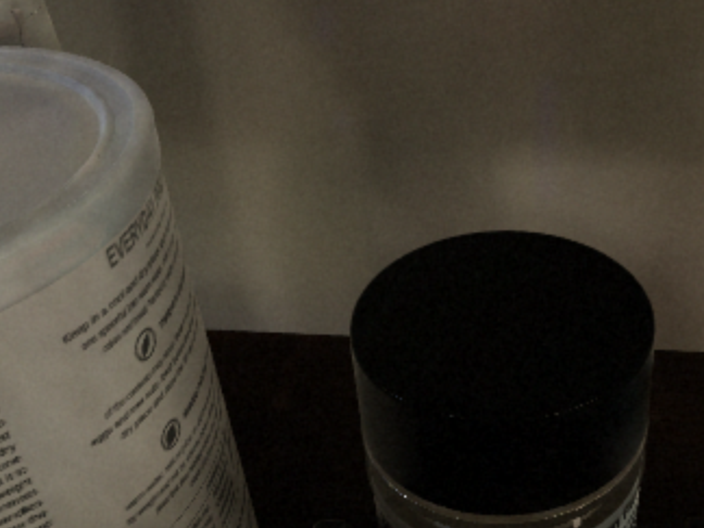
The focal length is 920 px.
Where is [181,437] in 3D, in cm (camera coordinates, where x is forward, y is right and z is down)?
(19.4, -3.3, 3.5)

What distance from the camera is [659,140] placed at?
38.3cm

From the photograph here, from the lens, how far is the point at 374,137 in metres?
0.42

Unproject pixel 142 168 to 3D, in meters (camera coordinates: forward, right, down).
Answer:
(0.172, -0.036, -0.017)

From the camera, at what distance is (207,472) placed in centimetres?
20.6

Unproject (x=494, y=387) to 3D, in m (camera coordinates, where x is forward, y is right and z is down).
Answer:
(0.146, 0.023, 0.020)

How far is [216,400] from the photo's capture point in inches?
8.40

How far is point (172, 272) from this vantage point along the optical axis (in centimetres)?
18.8

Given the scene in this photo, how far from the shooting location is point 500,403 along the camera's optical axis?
0.470 feet

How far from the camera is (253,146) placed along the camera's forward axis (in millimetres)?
437

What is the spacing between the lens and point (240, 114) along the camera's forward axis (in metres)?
0.43

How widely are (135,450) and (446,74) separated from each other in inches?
9.97

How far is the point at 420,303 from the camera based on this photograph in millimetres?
166
